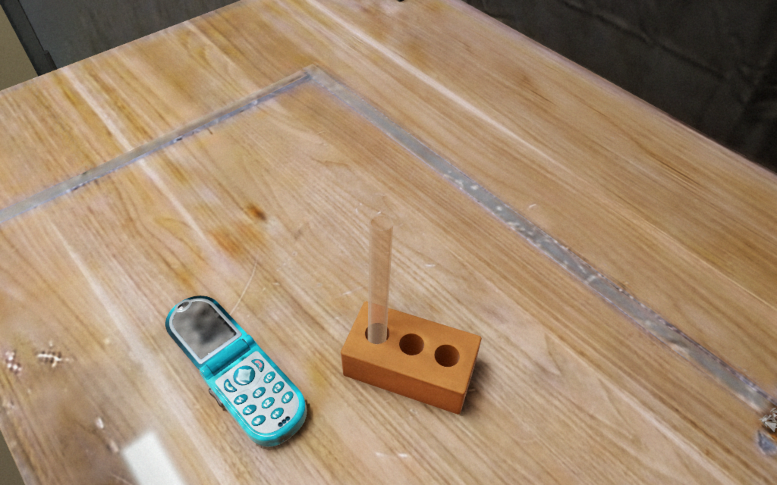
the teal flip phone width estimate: 5.2 centimetres
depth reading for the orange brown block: 45.0 centimetres
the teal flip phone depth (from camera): 47.1 centimetres
